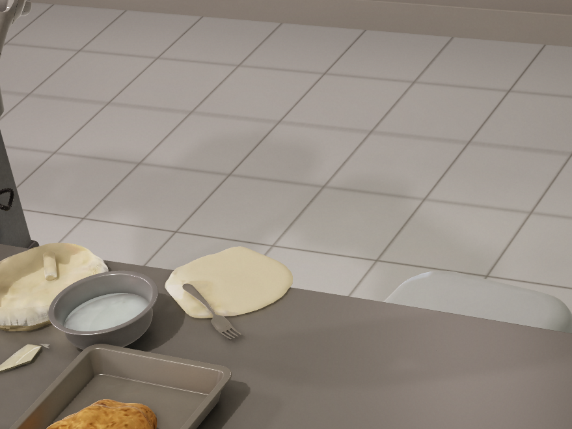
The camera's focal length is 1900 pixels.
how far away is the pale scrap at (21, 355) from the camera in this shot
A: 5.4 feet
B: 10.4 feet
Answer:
B
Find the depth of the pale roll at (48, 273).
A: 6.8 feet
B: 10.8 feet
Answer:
B
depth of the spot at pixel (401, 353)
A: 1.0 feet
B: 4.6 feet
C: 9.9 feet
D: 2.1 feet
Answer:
C
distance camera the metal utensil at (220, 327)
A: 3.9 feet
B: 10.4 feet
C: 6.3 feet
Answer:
B
